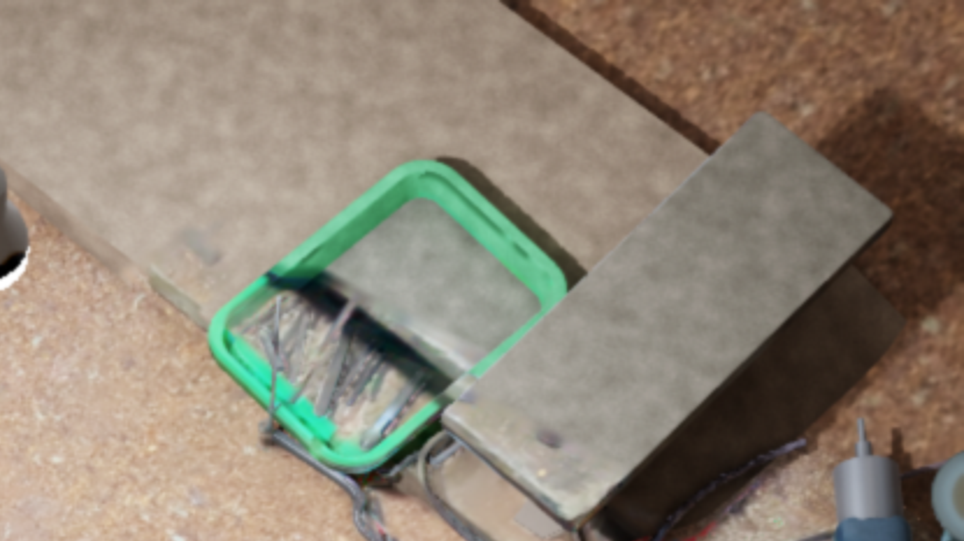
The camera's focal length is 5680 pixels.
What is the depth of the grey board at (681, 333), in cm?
474.9
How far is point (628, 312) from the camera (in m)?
4.582
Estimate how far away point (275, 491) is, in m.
4.636
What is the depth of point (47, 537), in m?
4.608
